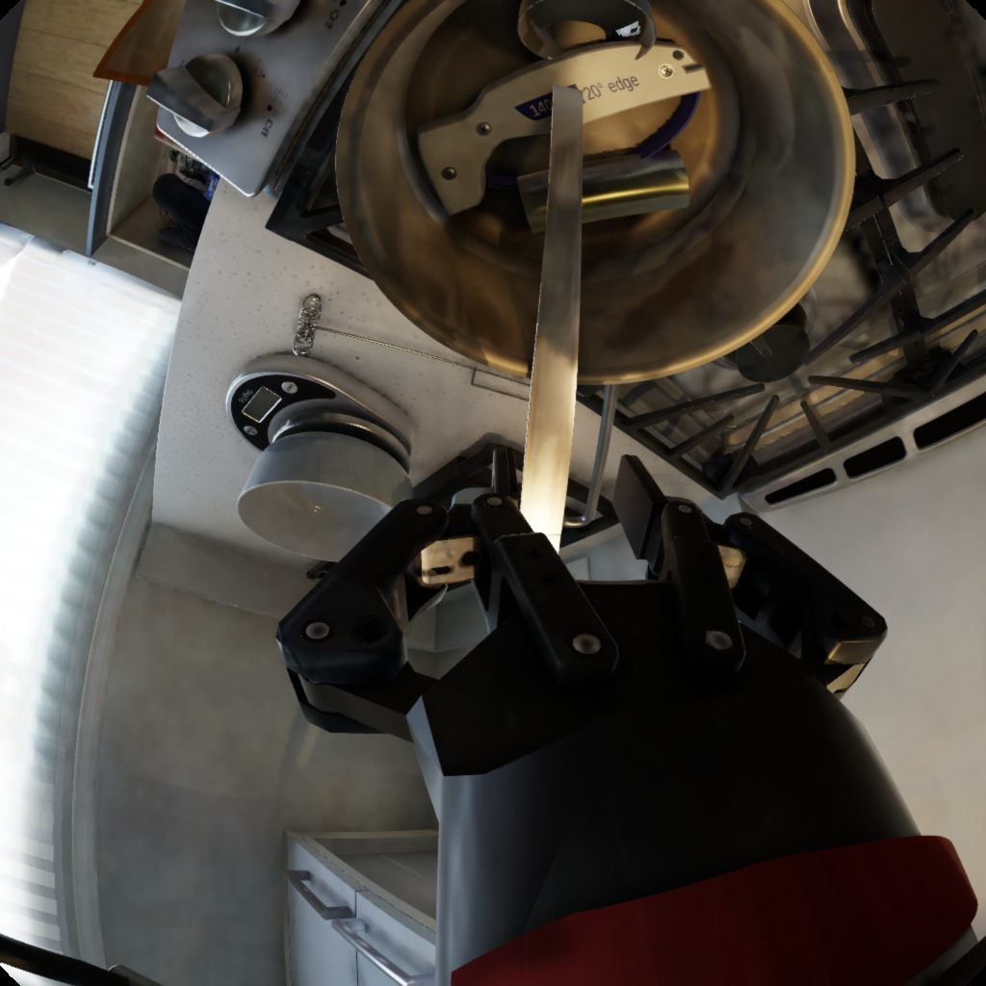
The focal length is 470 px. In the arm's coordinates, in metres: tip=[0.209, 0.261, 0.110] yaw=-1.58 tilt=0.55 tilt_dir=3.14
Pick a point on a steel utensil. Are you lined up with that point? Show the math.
Steel utensil: pixel (564, 231)
Where the gripper would land: (557, 402)
Offset right in the image ≈ -0.001 m
Offset up in the image ≈ 0.054 m
Image right, in the arm's axes = (cos(yaw), sin(yaw)) = (cos(-1.58), sin(-1.58)) = (-0.009, -1.000)
Image up, in the arm's axes = (-sin(yaw), cos(yaw)) = (1.000, -0.009)
Move = offset right * image right + offset up * image up = -0.001 * (-0.009, -1.000) + 0.054 * (1.000, -0.009) = (0.054, 0.001) m
Goal = tip + move = (0.209, 0.261) + (0.054, 0.001) = (0.263, 0.262) m
Distance to move = sqrt(0.054^2 + 0.001^2) = 0.054 m
Lined up (within 0.02 m)? 0.054 >= 0.02, so no
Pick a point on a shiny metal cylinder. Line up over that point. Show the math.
Shiny metal cylinder: pixel (648, 176)
Where the gripper would land: (557, 402)
Offset right in the image ≈ 0.039 m
Offset up in the image ≈ 0.071 m
Image right, in the arm's axes = (cos(yaw), sin(yaw)) = (cos(-1.58), sin(-1.58)) = (-0.009, -1.000)
Image up, in the arm's axes = (-sin(yaw), cos(yaw)) = (1.000, -0.009)
Move = offset right * image right + offset up * image up = 0.039 * (-0.009, -1.000) + 0.071 * (1.000, -0.009) = (0.071, -0.040) m
Goal = tip + move = (0.209, 0.261) + (0.071, -0.040) = (0.280, 0.221) m
Distance to move = sqrt(0.071^2 + (-0.040)^2) = 0.081 m
Lined up already (within 0.02 m)? 0.081 >= 0.02, so no
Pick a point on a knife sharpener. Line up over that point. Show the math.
Knife sharpener: pixel (463, 162)
Where the gripper would land: (557, 402)
Offset right in the image ≈ -0.046 m
Offset up in the image ≈ 0.065 m
Image right, in the arm's axes = (cos(yaw), sin(yaw)) = (cos(-1.58), sin(-1.58)) = (-0.009, -1.000)
Image up, in the arm's axes = (-sin(yaw), cos(yaw)) = (1.000, -0.009)
Move = offset right * image right + offset up * image up = -0.046 * (-0.009, -1.000) + 0.065 * (1.000, -0.009) = (0.065, 0.045) m
Goal = tip + move = (0.209, 0.261) + (0.065, 0.045) = (0.274, 0.306) m
Distance to move = sqrt(0.065^2 + 0.045^2) = 0.079 m
Lined up already (within 0.02 m)? 0.079 >= 0.02, so no
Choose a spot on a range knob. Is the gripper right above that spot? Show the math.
Range knob: pixel (194, 103)
Where the gripper would land: (557, 402)
Offset right in the image ≈ -0.188 m
Offset up in the image ≈ 0.108 m
Image right, in the arm's axes = (cos(yaw), sin(yaw)) = (cos(-1.58), sin(-1.58)) = (-0.009, -1.000)
Image up, in the arm's axes = (-sin(yaw), cos(yaw)) = (1.000, -0.009)
Move = offset right * image right + offset up * image up = -0.188 * (-0.009, -1.000) + 0.108 * (1.000, -0.009) = (0.110, 0.187) m
Goal = tip + move = (0.209, 0.261) + (0.110, 0.187) = (0.319, 0.448) m
Distance to move = sqrt(0.110^2 + 0.187^2) = 0.217 m
Lined up (within 0.02 m)? 0.217 >= 0.02, so no
